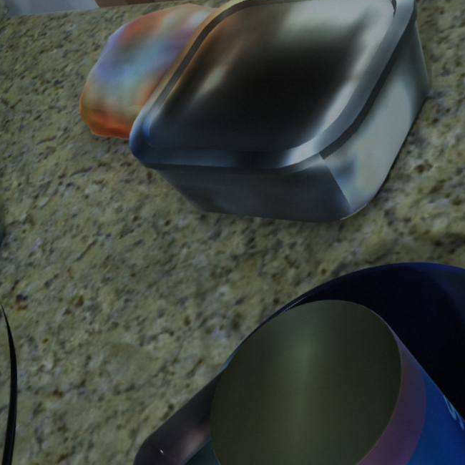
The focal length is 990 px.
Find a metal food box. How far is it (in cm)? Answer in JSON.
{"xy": [281, 140], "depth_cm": 52.1}
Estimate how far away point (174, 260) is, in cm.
60.2
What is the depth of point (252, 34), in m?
0.606
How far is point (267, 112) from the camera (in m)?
0.545
